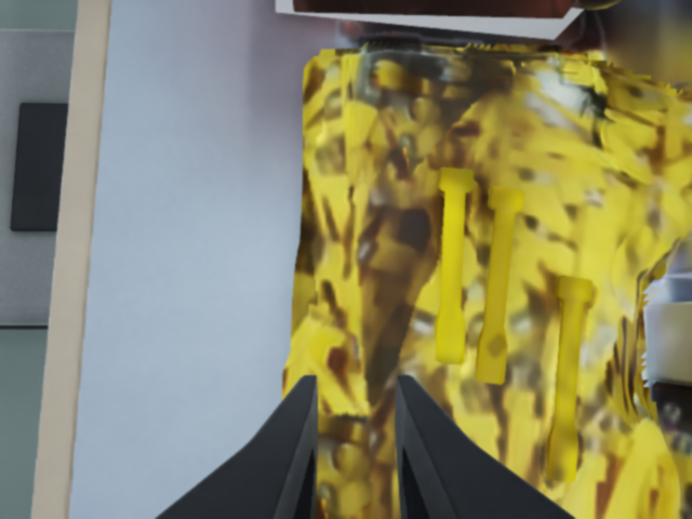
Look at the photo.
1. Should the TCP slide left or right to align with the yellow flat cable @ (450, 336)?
Easy: right.
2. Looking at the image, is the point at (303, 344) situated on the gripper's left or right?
Left for the point at (303, 344).
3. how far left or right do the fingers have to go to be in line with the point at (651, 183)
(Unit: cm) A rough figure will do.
It comes to 10 centimeters right.
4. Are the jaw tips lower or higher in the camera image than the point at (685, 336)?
The jaw tips are lower in the camera image.
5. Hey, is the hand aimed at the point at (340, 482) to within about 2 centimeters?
nope
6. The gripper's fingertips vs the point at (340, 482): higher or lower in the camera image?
In the camera image, the gripper's fingertips appear higher than the point at (340, 482).
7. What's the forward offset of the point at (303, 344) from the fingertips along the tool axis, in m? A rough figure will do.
Looks like 0.05 meters.
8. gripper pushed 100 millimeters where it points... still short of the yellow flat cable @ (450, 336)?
nope
